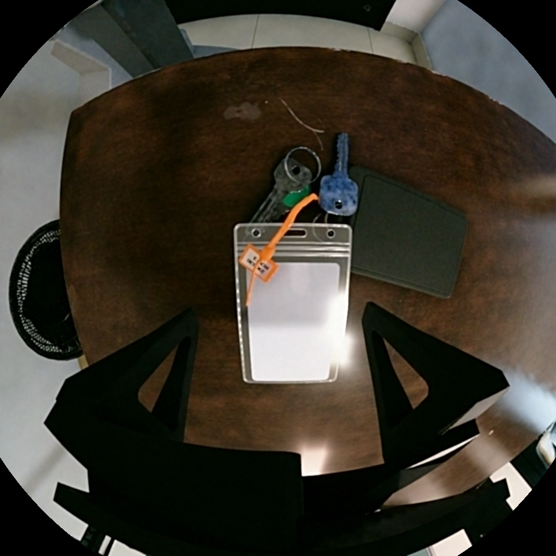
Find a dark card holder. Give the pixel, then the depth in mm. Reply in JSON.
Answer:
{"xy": [422, 260], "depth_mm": 130}

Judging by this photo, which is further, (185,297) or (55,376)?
(55,376)

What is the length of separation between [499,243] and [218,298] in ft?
0.785

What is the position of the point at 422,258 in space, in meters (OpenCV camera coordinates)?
(0.096, -0.013, 0.130)

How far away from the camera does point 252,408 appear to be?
0.158 m

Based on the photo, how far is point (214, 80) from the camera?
113mm

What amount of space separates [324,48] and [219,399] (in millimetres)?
284

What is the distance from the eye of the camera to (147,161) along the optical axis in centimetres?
12.5

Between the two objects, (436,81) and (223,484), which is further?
(436,81)

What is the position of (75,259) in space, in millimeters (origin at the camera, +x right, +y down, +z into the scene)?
(-168, -15, 137)

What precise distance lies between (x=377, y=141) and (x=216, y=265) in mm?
133

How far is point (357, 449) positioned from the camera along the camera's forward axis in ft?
0.556

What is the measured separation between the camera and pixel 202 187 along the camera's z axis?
12.9cm

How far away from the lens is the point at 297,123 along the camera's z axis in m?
0.121

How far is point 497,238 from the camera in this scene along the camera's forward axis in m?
0.132

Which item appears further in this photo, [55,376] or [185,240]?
[55,376]

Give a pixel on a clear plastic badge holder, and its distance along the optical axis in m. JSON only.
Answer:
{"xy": [289, 316], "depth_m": 0.137}

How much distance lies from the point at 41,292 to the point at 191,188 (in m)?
0.437

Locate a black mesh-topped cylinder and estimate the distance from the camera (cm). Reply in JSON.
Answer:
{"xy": [43, 275], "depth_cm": 27.7}

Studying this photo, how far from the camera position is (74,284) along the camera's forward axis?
14.1cm
